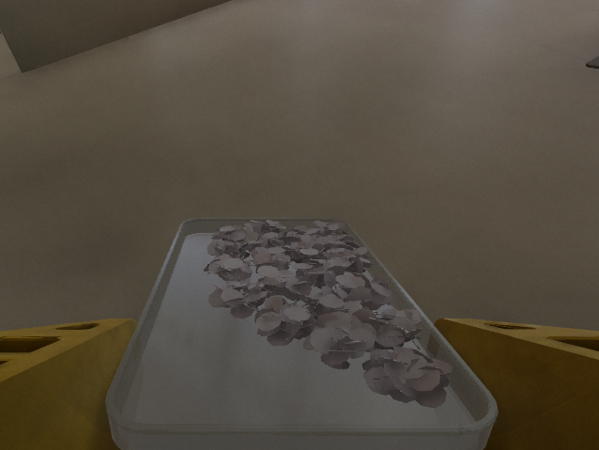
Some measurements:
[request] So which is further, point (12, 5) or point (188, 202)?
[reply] point (12, 5)
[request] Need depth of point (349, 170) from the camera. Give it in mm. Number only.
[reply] 339
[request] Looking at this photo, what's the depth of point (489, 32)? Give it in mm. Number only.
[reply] 555
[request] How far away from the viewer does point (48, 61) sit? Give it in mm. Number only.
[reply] 731
